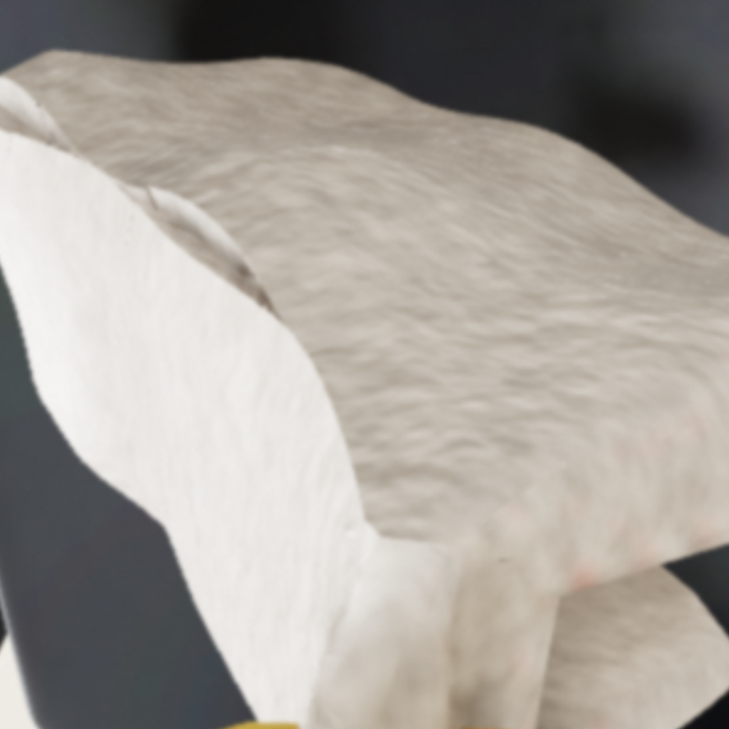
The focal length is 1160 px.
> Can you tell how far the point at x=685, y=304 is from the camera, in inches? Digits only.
4.6
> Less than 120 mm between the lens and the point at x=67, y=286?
no
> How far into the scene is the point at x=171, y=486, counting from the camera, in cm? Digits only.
13.5
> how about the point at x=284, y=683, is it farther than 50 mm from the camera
yes
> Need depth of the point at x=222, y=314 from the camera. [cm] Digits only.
11.5
